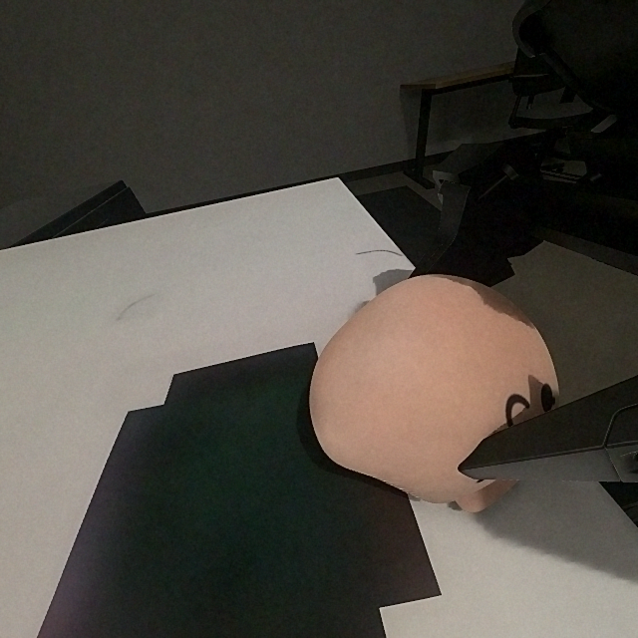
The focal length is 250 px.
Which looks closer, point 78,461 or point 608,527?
point 608,527

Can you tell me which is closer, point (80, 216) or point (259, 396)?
point (259, 396)

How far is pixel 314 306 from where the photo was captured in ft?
0.706

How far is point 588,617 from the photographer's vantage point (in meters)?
0.082

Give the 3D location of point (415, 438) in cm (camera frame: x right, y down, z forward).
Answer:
(2.8, 3.5, 7.4)

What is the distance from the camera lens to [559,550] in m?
0.093

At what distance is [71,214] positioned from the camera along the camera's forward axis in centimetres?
87.4

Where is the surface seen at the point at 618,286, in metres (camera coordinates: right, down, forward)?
(1.361, -0.147, 1.146)

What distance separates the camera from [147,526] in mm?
118

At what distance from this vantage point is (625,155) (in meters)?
0.077

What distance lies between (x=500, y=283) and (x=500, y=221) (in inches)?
56.19

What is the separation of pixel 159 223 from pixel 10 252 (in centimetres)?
27.3

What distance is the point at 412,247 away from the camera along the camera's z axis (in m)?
1.633

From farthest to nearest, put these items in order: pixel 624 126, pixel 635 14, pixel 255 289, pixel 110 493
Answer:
1. pixel 255 289
2. pixel 110 493
3. pixel 624 126
4. pixel 635 14

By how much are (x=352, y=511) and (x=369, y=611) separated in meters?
0.029

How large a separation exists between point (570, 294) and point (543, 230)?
149.2 cm

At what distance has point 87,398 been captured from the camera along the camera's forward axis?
0.180 m

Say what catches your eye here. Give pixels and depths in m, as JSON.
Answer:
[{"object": "rounded peach-colored toy", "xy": [413, 411], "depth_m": 0.072}]
